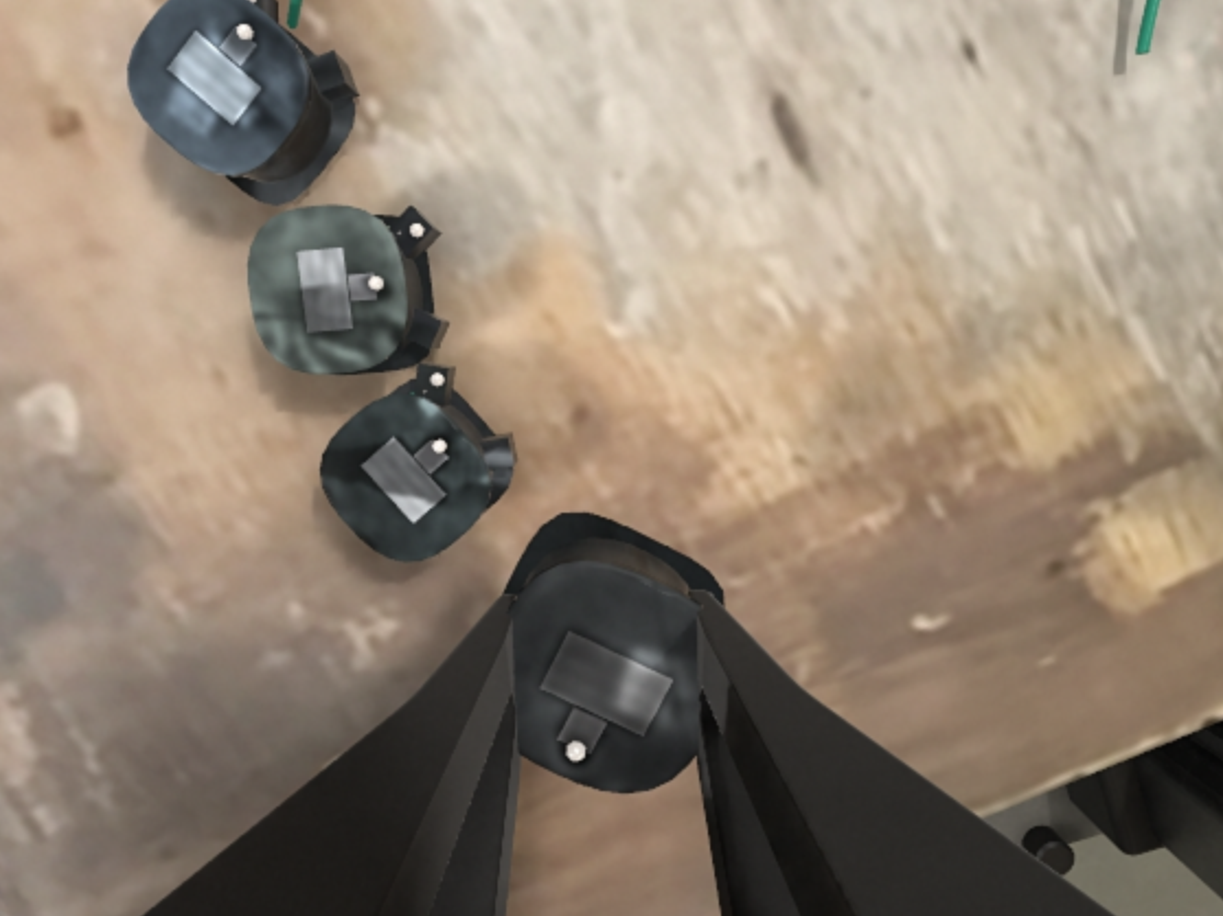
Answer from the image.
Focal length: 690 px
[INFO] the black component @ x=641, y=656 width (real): 1.0 inches
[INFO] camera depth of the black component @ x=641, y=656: 3.9 inches
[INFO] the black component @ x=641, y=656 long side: 1.5 inches
